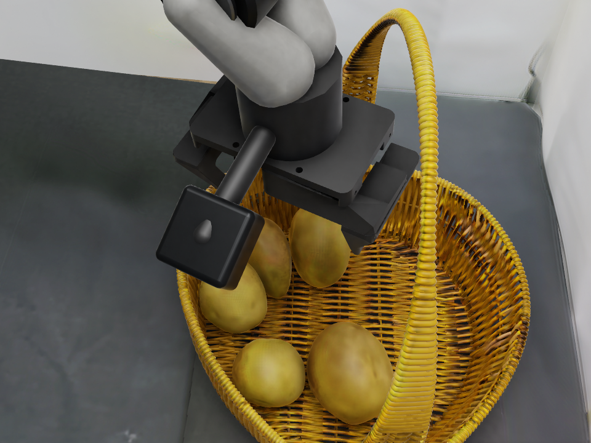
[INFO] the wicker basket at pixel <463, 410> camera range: 19.5 in
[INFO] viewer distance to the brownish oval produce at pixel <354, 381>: 19.2 in
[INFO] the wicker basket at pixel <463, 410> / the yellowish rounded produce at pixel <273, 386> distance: 5.2 in
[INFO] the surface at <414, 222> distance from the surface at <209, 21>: 12.8 in
